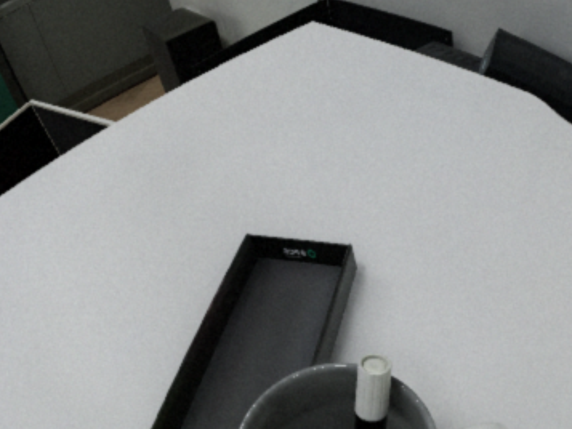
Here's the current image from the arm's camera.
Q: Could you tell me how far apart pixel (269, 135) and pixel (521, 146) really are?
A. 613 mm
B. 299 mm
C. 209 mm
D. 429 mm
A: B.
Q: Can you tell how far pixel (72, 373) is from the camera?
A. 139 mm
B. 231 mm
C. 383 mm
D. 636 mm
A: C.
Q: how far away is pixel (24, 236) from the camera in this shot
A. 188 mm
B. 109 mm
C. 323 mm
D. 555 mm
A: D.
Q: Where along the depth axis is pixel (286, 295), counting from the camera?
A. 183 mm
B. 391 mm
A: B.
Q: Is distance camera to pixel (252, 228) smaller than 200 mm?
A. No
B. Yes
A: A.
